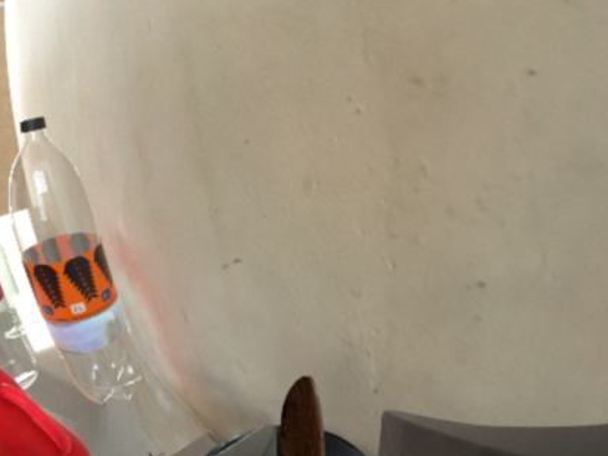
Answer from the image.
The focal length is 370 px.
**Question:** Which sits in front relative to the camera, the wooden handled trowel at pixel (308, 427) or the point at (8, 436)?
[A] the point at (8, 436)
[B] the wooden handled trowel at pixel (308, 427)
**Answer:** B

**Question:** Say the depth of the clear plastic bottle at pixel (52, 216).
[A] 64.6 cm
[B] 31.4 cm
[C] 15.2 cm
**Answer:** B

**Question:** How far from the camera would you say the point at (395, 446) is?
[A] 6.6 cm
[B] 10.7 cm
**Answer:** A

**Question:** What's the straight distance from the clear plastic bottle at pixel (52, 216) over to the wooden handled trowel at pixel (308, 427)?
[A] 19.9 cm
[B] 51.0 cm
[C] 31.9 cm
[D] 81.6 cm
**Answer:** C

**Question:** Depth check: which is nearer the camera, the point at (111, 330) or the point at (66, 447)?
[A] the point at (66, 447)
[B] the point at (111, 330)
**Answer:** A

